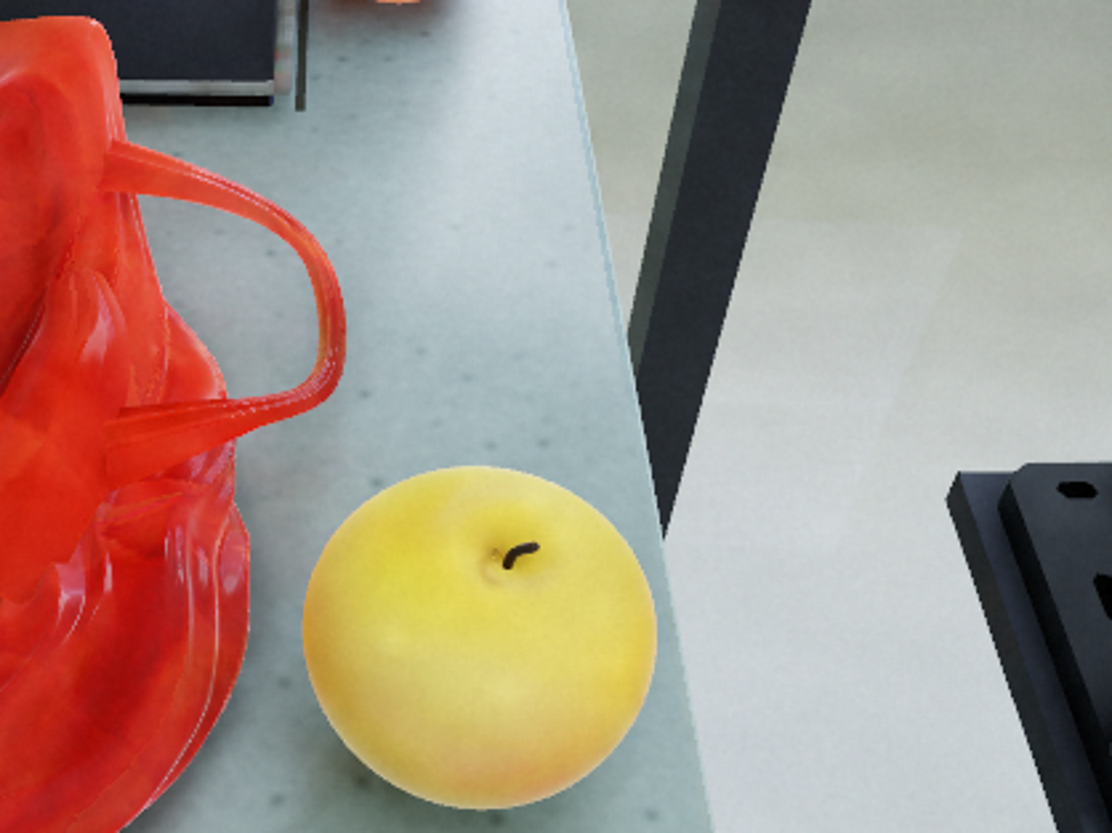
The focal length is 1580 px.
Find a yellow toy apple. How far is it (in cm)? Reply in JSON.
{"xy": [464, 698], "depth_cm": 32.8}
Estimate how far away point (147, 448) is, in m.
0.399
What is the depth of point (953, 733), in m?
1.293
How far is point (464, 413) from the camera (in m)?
0.462
